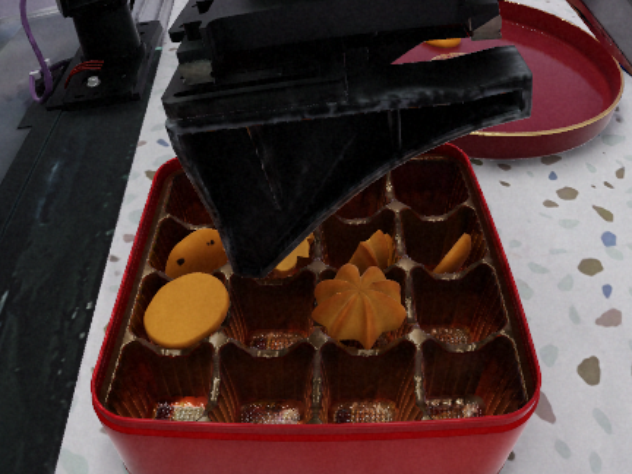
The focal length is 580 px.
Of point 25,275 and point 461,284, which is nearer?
point 461,284

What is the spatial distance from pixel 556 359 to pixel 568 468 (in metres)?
0.063

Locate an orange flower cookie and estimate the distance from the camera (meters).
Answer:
(365, 297), 0.252 meters

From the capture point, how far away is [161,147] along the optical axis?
455 millimetres

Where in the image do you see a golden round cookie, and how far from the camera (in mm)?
[202, 297], 264 mm

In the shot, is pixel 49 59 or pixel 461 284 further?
pixel 49 59

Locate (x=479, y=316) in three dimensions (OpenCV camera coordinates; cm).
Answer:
(8.3, 3.9, 28.3)

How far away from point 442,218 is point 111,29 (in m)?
0.396

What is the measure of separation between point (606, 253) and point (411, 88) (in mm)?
263

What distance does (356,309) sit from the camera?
0.826 ft

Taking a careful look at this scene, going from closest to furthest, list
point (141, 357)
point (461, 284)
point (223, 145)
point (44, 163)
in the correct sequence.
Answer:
point (223, 145)
point (141, 357)
point (461, 284)
point (44, 163)

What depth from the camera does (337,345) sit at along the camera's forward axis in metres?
0.243

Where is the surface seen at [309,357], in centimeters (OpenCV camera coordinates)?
(-0.2, 5.1, 24.4)

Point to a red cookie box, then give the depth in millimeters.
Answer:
(166, 465), 224 millimeters

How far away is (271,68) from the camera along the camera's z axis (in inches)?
6.01

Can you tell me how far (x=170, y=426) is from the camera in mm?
203

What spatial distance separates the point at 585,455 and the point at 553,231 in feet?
0.512

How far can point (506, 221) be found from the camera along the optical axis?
14.61 inches

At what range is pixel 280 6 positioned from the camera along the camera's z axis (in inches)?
5.56

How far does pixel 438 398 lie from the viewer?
0.266 meters
